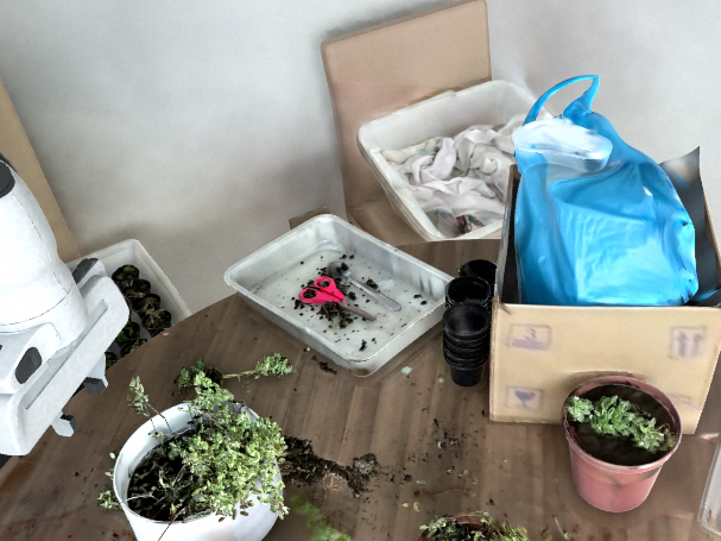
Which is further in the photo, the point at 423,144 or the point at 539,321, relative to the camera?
the point at 423,144

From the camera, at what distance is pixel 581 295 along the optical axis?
0.85 m

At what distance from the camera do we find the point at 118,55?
64.93 inches

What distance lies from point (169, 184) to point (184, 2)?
0.41 m

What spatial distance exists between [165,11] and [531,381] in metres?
1.14

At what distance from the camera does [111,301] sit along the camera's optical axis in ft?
2.83

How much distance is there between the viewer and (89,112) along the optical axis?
168.6cm

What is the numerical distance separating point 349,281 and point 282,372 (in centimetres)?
20.5

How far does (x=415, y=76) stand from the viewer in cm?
179.3

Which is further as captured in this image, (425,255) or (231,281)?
(425,255)

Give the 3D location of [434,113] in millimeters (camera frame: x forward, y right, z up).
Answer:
(1810, 171, 361)

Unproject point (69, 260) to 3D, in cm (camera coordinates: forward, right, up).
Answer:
(174.3, -61.5, 2.0)

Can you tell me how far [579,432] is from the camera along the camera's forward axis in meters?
0.83

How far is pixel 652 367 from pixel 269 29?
1219 millimetres

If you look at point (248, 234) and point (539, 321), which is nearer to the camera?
point (539, 321)

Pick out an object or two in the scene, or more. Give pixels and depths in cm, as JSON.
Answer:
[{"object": "pink handled scissors", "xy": [356, 310], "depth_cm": 115.7}, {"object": "pinkish pot", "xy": [634, 427], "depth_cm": 81.7}, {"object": "tray", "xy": [272, 294], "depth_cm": 121.7}, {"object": "white planter", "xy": [220, 485], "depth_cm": 81.7}, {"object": "blue plastic bag", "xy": [570, 202], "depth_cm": 85.5}]

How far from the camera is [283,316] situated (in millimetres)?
1097

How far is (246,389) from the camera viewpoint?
42.33 inches
